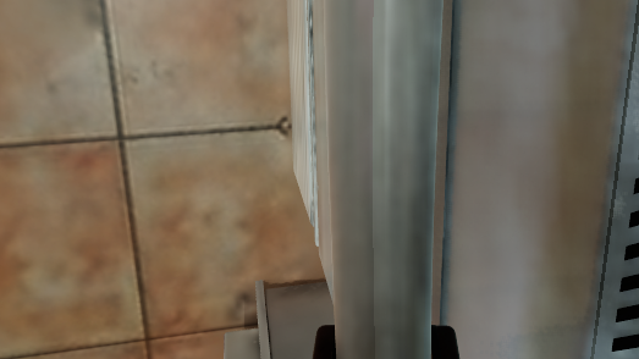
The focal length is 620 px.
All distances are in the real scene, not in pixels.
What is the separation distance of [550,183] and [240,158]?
2.791 feet

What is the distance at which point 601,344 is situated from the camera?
15.3 cm

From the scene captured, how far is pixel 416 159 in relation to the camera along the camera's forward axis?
10.0 centimetres

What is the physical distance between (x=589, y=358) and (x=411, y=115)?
98 millimetres

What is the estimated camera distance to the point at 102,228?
1.009 meters

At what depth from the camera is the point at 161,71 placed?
3.030 ft

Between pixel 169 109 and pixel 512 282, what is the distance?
815 mm

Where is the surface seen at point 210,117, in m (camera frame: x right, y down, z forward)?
(-0.164, -0.097, 0.962)

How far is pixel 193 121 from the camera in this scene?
3.151 feet

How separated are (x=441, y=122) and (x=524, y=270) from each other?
0.079 m

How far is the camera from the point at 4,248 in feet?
3.277

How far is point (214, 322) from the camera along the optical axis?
110.7 centimetres

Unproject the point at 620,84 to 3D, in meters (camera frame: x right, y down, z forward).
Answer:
(0.066, -0.021, 0.129)

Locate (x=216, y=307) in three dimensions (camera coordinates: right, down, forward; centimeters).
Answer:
(-16.9, 21.3, 109.5)

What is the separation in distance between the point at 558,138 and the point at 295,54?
2.238 feet

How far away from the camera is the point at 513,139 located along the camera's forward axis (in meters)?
0.185

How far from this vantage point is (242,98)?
0.956m

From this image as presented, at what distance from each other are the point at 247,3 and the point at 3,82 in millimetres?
356
